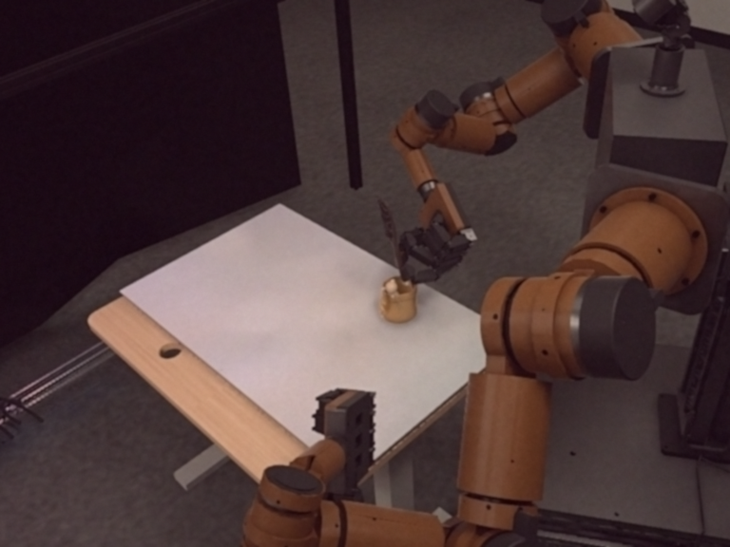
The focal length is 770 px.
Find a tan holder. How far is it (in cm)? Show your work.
Position in the image: (395, 297)
Edges: (398, 275), (398, 323)
Apparent size = 323 - 275 = 48 px
True size ~ 10.8 cm
Distance = focal length * true size / apparent size = 770 * 10.8 / 48 = 173.2 cm
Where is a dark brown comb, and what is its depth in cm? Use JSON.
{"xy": [383, 203], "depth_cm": 156.8}
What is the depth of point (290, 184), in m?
3.210
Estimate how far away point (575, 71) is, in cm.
176.2
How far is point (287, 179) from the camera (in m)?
3.187
